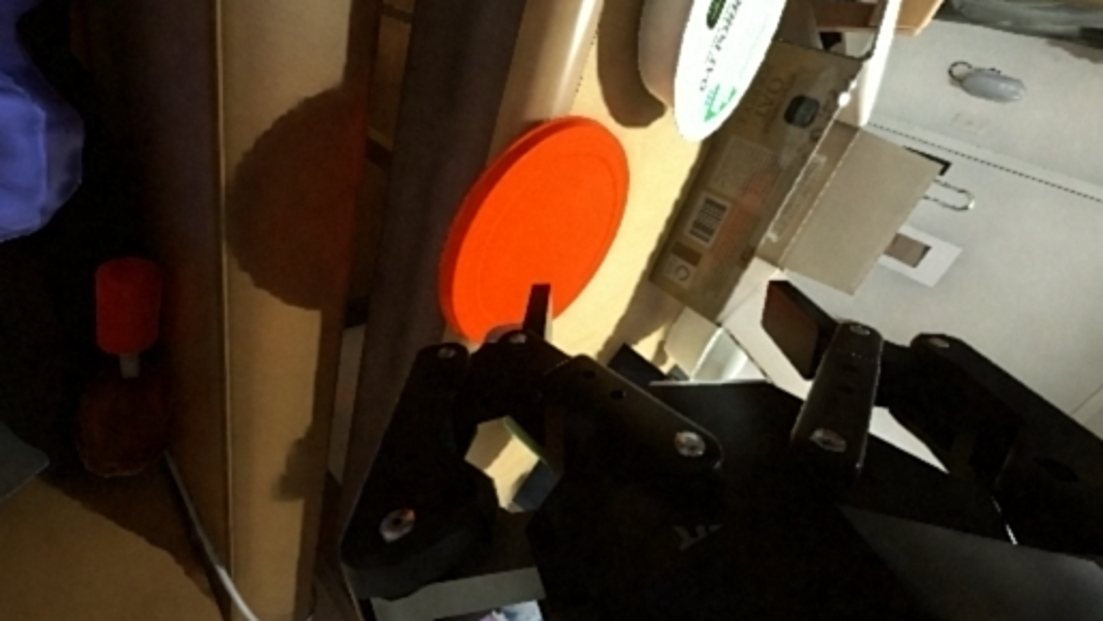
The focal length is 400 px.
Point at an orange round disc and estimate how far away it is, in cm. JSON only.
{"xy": [564, 243], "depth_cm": 26.9}
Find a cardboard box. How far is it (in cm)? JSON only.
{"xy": [776, 127], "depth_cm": 38.6}
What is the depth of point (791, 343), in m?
0.142
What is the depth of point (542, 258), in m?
0.257
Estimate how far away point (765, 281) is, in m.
0.660
